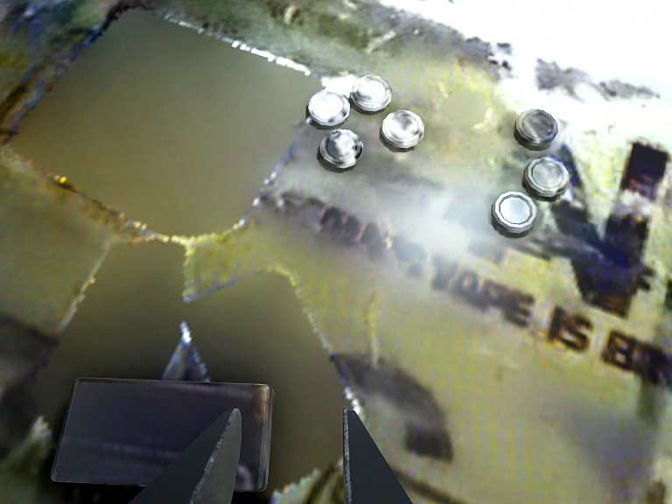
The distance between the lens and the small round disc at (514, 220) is 123 millimeters.
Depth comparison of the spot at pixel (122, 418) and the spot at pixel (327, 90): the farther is the spot at pixel (327, 90).
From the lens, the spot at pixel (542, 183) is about 127 millimeters away.
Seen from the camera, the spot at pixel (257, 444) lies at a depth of 99 millimeters.
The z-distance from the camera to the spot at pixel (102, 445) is 99 millimeters.
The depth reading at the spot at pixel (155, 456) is 99 millimeters.
